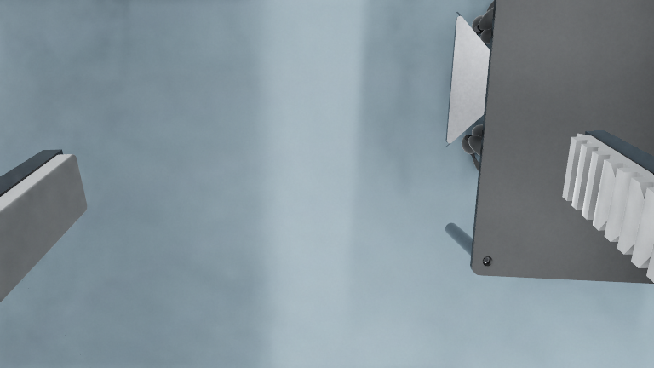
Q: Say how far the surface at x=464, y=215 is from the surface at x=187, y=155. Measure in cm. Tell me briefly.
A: About 52 centimetres apart.
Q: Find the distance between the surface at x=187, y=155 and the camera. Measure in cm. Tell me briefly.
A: Roughly 96 centimetres.
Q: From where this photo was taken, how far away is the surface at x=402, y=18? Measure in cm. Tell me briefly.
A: Roughly 94 centimetres from the viewpoint.
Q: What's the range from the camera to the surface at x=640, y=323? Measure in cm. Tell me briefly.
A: Roughly 102 centimetres.
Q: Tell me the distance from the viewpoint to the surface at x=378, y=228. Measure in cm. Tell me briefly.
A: Close to 99 centimetres.
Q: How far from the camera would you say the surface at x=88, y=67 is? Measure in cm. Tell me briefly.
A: Roughly 94 centimetres from the viewpoint.
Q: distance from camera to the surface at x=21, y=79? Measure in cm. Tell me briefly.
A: 94 centimetres.
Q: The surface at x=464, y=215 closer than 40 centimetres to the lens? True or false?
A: False
